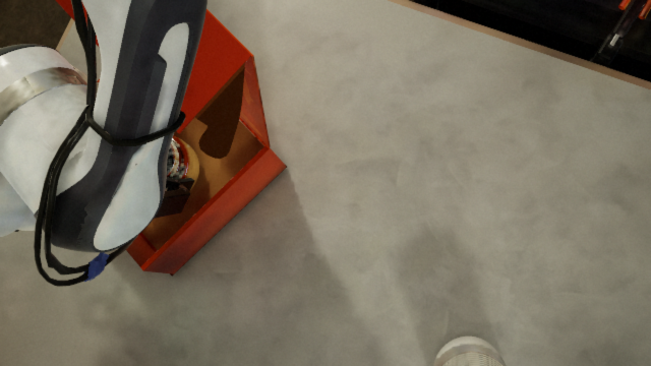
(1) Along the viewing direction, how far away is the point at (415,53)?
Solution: 33.1 inches.
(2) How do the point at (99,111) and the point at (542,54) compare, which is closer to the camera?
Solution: The point at (99,111).
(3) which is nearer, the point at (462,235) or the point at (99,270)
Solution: The point at (99,270).
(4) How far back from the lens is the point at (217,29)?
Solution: 22.1 inches.
